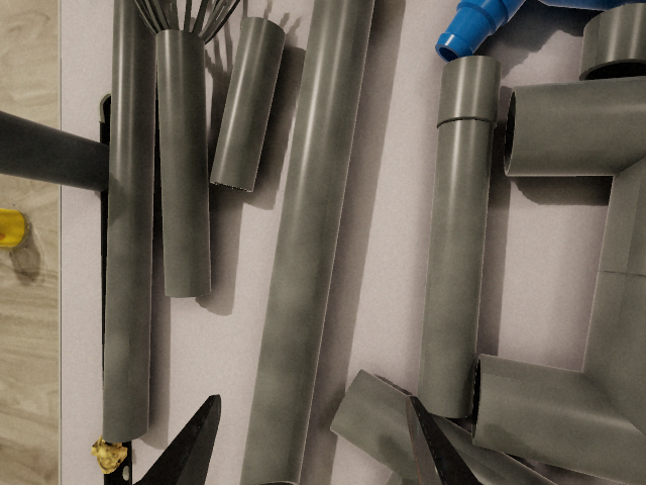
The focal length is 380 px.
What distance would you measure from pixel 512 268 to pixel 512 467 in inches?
2.85

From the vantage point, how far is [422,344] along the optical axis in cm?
14.8

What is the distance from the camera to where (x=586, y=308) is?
0.468 feet

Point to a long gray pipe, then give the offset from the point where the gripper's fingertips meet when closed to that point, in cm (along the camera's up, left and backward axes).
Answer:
(317, 180), offset (6.8, 0.0, -5.3)

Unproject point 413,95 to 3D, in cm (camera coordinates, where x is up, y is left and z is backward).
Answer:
(6.6, -4.0, -16.8)

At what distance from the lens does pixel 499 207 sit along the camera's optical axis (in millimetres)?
154

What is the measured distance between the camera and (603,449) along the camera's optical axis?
0.113 meters

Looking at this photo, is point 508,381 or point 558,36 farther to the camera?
point 558,36

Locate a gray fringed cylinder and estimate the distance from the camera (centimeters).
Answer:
[190, 93], 17.5 centimeters

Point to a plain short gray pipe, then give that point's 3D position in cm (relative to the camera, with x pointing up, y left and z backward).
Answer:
(228, 156), at (4.0, 4.4, -17.4)

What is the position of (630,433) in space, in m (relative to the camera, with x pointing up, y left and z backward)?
(-0.057, -0.091, -0.111)

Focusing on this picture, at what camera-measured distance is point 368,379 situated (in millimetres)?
153

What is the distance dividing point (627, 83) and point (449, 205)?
0.210ft

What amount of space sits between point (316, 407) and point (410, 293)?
7.0 cm

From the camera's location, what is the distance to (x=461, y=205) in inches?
5.49

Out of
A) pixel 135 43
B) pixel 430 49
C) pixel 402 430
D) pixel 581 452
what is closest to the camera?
pixel 581 452

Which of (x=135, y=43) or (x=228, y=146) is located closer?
(x=228, y=146)

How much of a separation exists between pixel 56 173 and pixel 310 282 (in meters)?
0.148

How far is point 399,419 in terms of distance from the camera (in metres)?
0.141

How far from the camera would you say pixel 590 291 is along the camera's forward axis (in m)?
0.142
